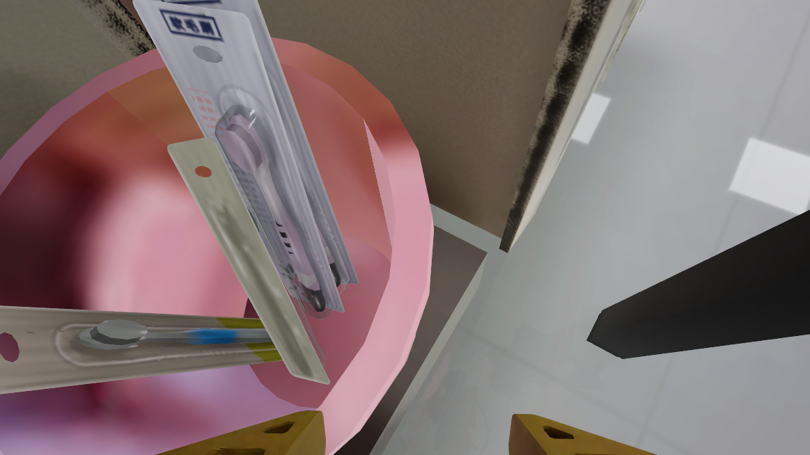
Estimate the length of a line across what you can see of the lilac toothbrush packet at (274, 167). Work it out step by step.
Physical span ≈ 16.9 cm
Opposite edges: (186, 5), (332, 274)
Span in pixels = √((332 - 186)² + (274 - 5)²) = 306 px
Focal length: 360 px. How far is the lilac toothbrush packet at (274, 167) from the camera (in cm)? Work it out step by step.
Distance from the camera = focal length · physical span / span in pixels = 360 · 16.9 / 306 = 19.9 cm
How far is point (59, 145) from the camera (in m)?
0.181
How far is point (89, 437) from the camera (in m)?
0.160
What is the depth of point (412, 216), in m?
0.139
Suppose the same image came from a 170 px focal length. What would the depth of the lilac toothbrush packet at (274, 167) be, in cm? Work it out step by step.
Distance from the camera = focal length · physical span / span in pixels = 170 · 16.9 / 306 = 9.4 cm
